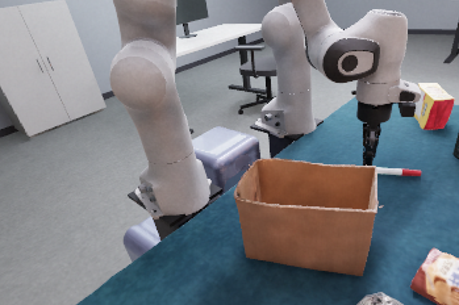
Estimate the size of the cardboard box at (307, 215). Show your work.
True size ≈ 22.3 cm
Edge pixels: (238, 210), (373, 221)
Size in pixels = √((373 - 238)² + (221 - 210)²) = 135 px
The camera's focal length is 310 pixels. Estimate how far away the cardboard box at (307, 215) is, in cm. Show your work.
Distance = focal length × true size / size in pixels = 310 × 22.3 / 135 = 51.2 cm
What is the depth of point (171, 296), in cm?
56.0
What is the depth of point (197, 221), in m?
0.725
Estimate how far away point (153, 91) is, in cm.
52.4
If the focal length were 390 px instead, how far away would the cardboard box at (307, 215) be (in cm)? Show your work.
Distance = focal length × true size / size in pixels = 390 × 22.3 / 135 = 64.4 cm
